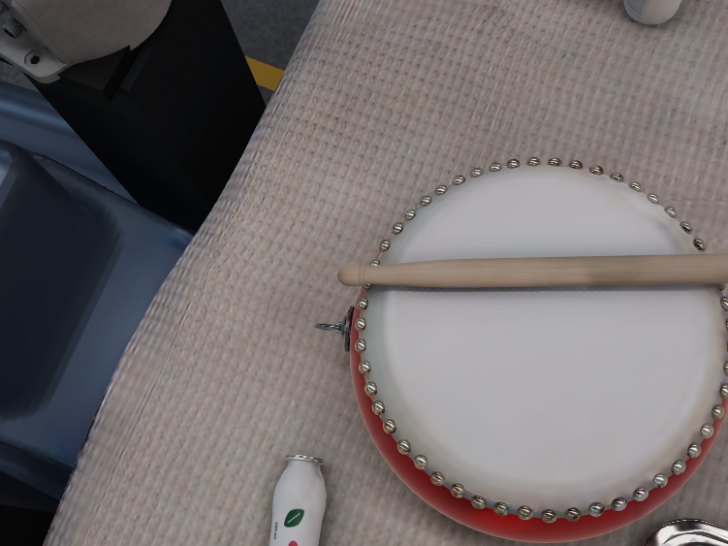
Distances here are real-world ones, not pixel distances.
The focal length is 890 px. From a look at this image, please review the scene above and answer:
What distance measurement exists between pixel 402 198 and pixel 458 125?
0.076m

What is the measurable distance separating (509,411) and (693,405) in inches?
3.97

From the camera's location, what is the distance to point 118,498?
0.637m

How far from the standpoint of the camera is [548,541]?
20.84 inches

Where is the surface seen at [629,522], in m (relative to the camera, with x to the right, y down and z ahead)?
(0.156, 0.146, 0.522)

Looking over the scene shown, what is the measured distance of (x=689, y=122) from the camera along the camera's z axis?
0.687 meters

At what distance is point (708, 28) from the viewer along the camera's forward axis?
71.2 centimetres

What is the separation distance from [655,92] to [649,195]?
19.1cm

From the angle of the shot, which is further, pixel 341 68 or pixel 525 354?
pixel 341 68

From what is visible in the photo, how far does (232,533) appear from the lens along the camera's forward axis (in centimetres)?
62.1

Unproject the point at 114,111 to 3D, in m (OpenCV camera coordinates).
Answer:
(-0.231, -0.150, 0.823)

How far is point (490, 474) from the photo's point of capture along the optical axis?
491mm

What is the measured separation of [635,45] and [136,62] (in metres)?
0.418

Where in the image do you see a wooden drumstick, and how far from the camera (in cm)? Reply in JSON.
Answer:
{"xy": [405, 275], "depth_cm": 51.9}

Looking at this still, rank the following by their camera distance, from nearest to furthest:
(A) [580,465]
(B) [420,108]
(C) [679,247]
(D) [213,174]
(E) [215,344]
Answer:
(A) [580,465]
(C) [679,247]
(E) [215,344]
(B) [420,108]
(D) [213,174]

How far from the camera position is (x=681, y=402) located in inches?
19.36

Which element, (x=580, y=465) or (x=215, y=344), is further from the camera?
(x=215, y=344)

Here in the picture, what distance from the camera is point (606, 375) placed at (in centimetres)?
50.1
